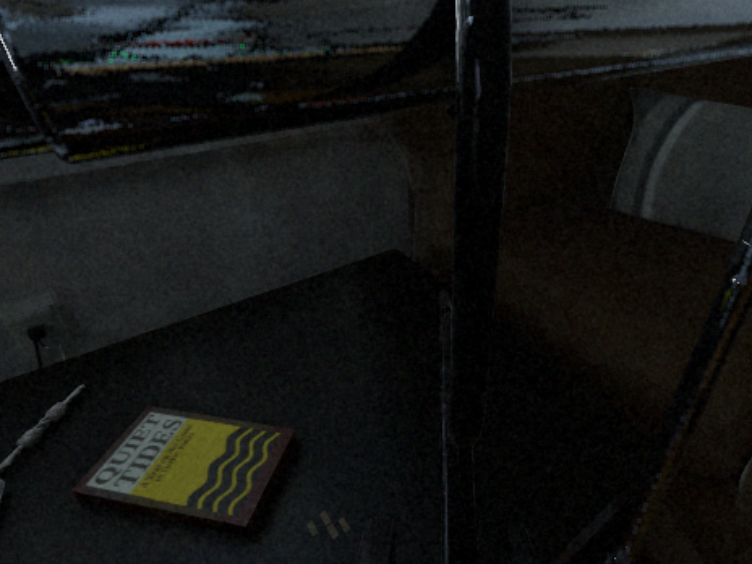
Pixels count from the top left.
- From the clothes rack at (302, 15), how far is the yellow book at (198, 485) in cm? Number only.
= 48.9
- Ignore everything else; how wide is the yellow book at (198, 485) in cm? Number only.
= 11.3
- Can you tell how far the yellow book at (198, 485) is from the camera in cm? Number only.
= 40.7
